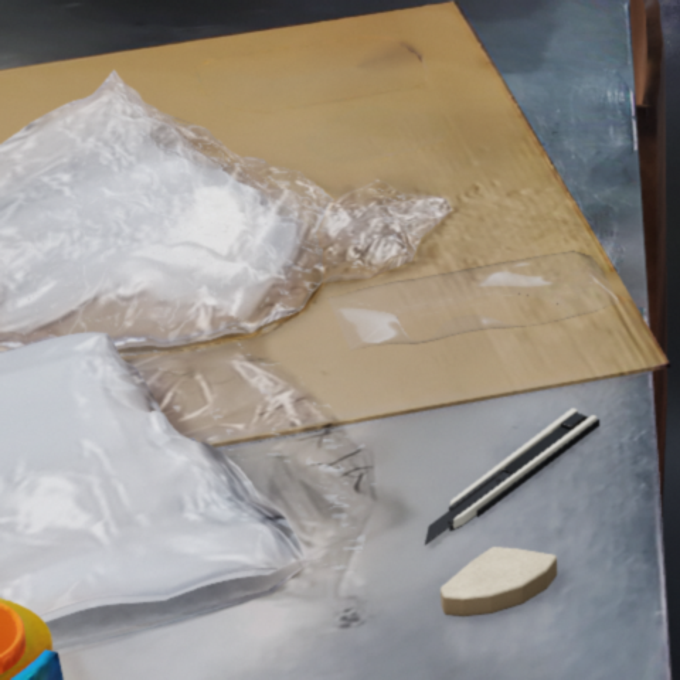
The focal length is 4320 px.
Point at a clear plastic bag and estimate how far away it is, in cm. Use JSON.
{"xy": [519, 295], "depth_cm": 272.4}
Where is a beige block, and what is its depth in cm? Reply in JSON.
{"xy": [510, 571], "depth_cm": 247.7}
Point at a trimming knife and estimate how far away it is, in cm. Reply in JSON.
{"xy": [469, 500], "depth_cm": 256.0}
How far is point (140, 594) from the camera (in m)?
2.46
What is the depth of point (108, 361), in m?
2.68
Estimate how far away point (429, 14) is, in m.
3.13
